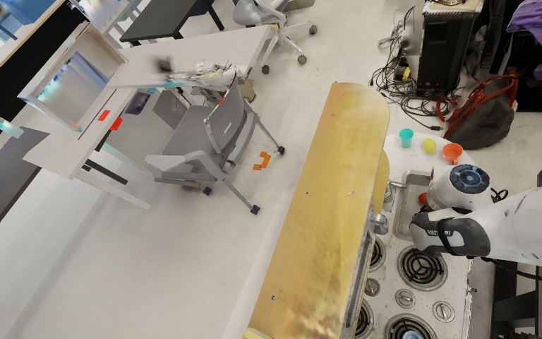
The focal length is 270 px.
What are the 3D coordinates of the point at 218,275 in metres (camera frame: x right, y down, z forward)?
(-0.328, 0.658, 1.698)

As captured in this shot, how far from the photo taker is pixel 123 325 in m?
1.785

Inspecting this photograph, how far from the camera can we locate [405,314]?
0.772 m

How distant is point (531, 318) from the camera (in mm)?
794

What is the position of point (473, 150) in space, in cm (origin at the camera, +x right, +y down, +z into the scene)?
(109.2, -10.5, 147.0)

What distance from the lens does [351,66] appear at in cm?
212.0

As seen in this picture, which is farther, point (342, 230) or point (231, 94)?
point (231, 94)

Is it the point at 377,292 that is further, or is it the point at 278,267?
the point at 377,292

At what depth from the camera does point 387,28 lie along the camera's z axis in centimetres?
216.1

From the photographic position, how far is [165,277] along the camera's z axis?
6.044ft

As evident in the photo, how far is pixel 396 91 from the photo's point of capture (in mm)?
1844

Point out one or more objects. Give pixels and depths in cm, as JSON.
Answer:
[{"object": "light grey chair", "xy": [273, 15], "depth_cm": 202.5}, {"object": "bag", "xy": [487, 111], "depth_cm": 122.5}, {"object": "teal cup", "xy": [407, 135], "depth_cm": 101.5}, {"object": "orange cup", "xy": [451, 157], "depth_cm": 94.0}]

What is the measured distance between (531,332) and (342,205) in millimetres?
1143

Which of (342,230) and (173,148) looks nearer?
(342,230)

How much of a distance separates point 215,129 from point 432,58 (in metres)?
1.228

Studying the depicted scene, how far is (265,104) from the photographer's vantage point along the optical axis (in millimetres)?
2292

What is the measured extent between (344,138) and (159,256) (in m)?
1.762

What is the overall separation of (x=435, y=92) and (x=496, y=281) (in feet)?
3.548
